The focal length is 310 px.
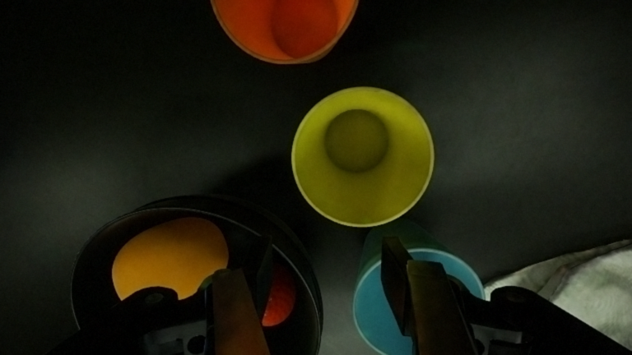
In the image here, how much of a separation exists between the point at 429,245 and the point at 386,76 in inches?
5.21

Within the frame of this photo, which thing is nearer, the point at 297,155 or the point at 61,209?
the point at 297,155

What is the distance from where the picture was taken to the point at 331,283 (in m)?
0.281

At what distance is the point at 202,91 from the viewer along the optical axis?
256mm

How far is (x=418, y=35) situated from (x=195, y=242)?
0.217 meters

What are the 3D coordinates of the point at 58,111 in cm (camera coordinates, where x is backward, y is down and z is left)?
(-27.0, -5.7, 22.3)

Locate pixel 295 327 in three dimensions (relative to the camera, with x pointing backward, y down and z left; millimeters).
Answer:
(-251, 121, 16)

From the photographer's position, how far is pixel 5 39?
262 mm

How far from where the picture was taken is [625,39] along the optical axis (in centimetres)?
22.2

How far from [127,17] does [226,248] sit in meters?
0.200

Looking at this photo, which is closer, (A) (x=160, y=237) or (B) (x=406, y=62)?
(A) (x=160, y=237)

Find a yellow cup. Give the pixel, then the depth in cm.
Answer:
(360, 161), 25.3 cm

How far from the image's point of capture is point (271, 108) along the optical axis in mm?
254

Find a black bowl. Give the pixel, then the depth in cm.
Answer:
[257, 212], 20.5 cm

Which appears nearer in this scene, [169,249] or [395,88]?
[169,249]

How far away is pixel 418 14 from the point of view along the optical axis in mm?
231

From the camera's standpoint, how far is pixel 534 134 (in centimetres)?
24.0

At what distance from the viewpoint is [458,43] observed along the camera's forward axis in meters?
0.232

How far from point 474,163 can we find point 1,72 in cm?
40.5
